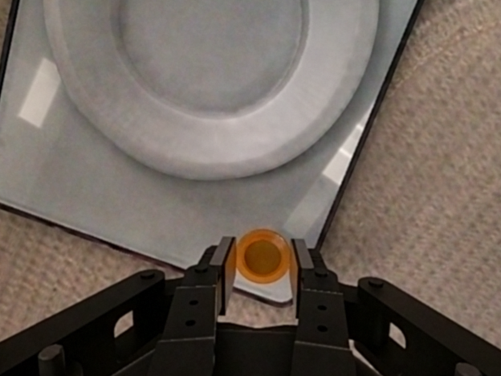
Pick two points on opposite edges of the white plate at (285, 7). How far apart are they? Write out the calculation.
Actual size ≈ 18.0 cm
Edges: (45, 24), (377, 24)
Size in pixels = 377 − 45 = 332 px
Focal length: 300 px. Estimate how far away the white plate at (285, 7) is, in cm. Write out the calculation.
Distance = focal length × actual size ÷ size in pixels = 300 × 18.0 ÷ 332 = 16.3 cm
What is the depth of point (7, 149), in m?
0.197
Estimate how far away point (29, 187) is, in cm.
20.0
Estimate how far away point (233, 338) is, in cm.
7.8
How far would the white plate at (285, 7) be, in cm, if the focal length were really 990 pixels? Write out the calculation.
Distance = focal length × actual size ÷ size in pixels = 990 × 18.0 ÷ 332 = 53.7 cm
